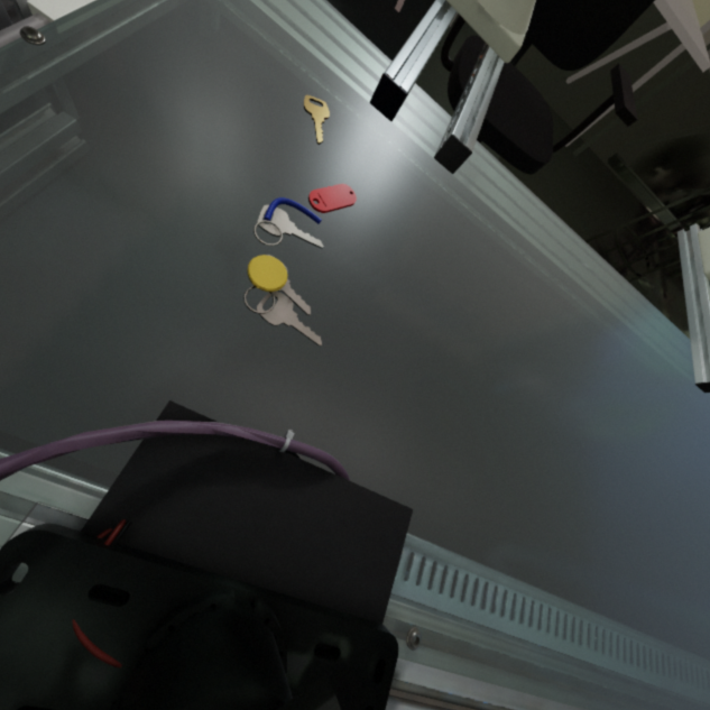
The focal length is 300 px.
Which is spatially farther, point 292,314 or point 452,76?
point 452,76

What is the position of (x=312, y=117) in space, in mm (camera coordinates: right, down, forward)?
(-41, -219, 274)

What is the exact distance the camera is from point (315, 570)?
6.78 inches

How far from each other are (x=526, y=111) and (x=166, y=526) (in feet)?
5.242

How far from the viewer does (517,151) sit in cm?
105.3

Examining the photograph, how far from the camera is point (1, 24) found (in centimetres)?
18.9

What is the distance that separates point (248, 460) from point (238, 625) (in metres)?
0.072

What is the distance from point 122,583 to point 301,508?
0.279ft

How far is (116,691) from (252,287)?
0.207 meters

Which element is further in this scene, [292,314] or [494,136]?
[494,136]

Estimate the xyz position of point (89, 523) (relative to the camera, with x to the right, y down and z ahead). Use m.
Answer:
(-0.125, 0.079, 0.136)

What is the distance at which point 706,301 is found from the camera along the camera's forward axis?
21.15 inches

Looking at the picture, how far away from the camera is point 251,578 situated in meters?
0.158

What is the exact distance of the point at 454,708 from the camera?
20.9 centimetres

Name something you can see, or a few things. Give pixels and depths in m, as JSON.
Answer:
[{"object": "brass key", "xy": [310, 108], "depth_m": 0.275}]

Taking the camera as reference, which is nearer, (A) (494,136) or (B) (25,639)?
(B) (25,639)

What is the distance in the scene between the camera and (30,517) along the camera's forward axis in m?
0.145

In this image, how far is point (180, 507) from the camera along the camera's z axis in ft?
0.500
